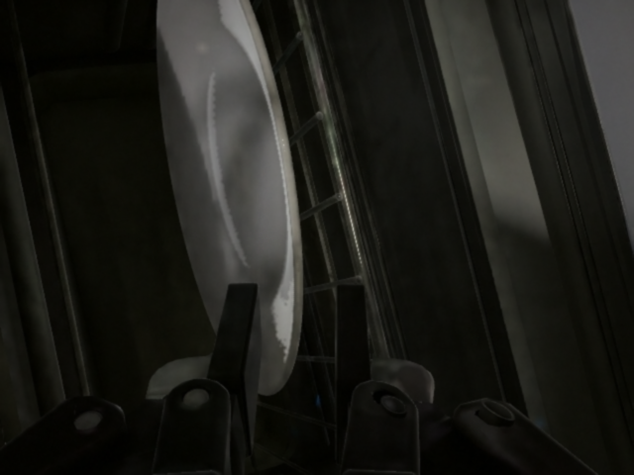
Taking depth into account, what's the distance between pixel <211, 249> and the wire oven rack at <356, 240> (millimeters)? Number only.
138
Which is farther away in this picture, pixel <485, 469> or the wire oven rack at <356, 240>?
wire oven rack at <356, 240>
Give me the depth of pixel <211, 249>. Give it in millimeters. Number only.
314
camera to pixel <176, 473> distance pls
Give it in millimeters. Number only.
102
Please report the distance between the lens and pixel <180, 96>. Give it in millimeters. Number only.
307
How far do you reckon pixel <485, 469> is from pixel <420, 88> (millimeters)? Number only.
137
